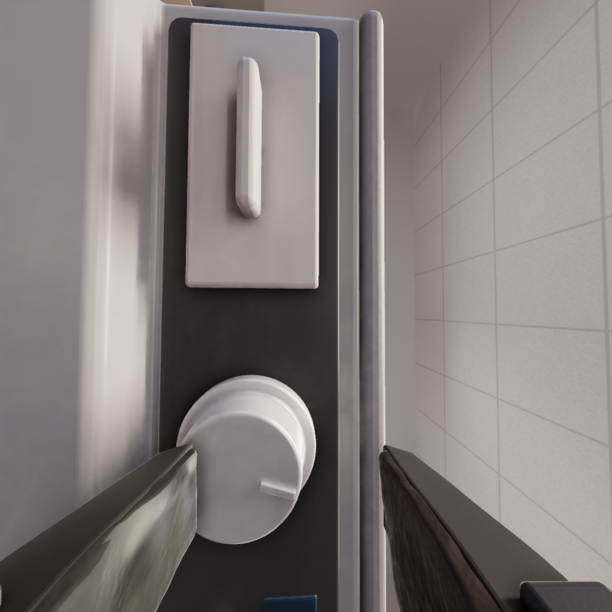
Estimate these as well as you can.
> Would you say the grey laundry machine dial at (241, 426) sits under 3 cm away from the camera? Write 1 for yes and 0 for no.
0
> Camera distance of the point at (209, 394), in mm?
74 mm.
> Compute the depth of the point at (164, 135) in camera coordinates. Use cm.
8.4 cm.
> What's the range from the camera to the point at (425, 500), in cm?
4.0 cm.
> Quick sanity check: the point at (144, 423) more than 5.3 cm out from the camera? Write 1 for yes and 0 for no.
1
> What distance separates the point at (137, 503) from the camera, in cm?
3.9 cm.
